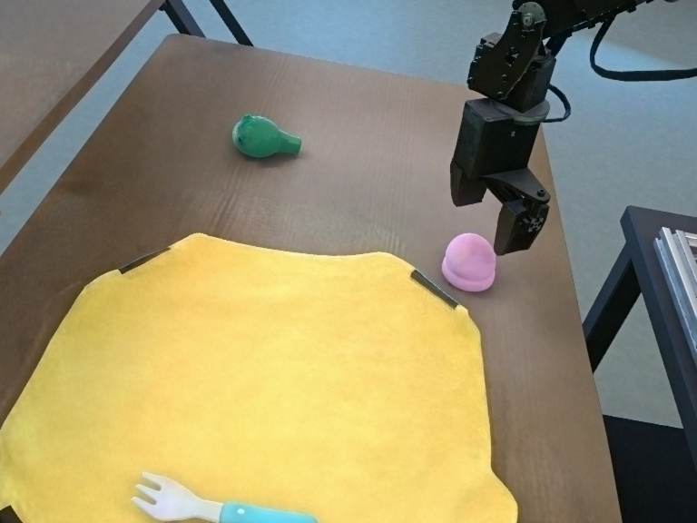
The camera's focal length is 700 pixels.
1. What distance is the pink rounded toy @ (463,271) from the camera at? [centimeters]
Around 54.2 cm.
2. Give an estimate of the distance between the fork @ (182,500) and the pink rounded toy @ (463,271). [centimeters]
I'd say 27.1 cm.
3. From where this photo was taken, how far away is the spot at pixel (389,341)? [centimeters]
It's roughly 50.0 cm from the lens.
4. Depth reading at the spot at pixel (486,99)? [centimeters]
Its depth is about 46.9 cm.
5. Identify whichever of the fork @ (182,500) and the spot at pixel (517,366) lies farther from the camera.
The farther one is the spot at pixel (517,366).
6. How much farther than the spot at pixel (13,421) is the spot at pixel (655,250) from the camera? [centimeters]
That's about 22.0 cm.
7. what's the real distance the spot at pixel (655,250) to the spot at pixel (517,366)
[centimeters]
Around 21.7 cm, point to point.
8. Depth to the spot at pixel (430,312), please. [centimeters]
Roughly 51.8 cm.
